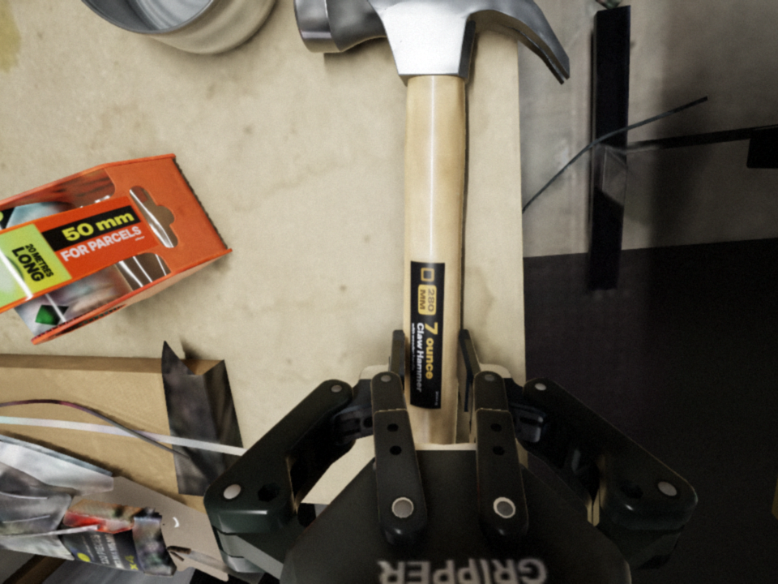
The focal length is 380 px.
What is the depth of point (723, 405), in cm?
111.0
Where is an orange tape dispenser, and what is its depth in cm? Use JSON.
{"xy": [72, 262], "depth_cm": 15.8}
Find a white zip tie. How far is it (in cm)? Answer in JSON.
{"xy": [16, 421], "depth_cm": 24.2}
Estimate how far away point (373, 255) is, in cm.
19.2
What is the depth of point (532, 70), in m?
0.947
